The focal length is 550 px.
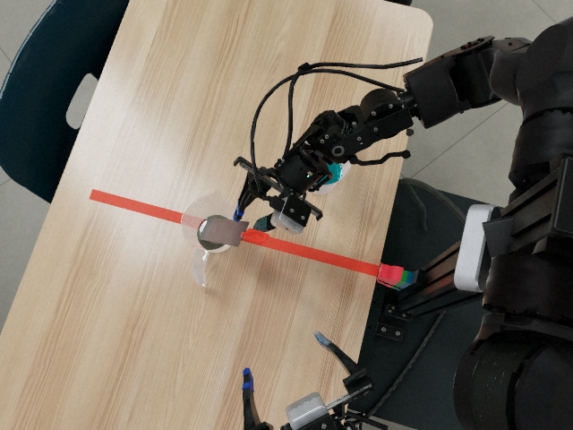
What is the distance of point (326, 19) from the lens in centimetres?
109.0

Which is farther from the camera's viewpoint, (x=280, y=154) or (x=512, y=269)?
(x=280, y=154)

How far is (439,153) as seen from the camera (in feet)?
5.964

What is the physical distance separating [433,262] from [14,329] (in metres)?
0.712

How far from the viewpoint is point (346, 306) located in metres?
0.950

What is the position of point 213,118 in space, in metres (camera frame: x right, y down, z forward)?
(-0.138, -0.182, 1.037)

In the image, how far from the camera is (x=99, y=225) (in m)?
0.985

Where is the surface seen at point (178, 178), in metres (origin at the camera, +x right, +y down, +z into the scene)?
(-0.198, -0.067, 1.007)

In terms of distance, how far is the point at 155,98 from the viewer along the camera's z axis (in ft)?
3.435

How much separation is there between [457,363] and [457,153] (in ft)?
2.894

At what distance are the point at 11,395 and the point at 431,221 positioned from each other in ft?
2.869

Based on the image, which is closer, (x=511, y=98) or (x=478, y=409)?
(x=478, y=409)

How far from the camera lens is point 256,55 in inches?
42.12

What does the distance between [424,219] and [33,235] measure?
1.243 m

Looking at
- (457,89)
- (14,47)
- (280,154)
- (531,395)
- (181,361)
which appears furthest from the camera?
(14,47)

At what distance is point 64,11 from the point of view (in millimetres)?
1027

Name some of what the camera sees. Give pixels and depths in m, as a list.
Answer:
- clear measuring cup (200, 213): 0.953 m
- red strip (232, 232): 0.886 m

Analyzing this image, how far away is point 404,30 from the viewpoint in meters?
1.085
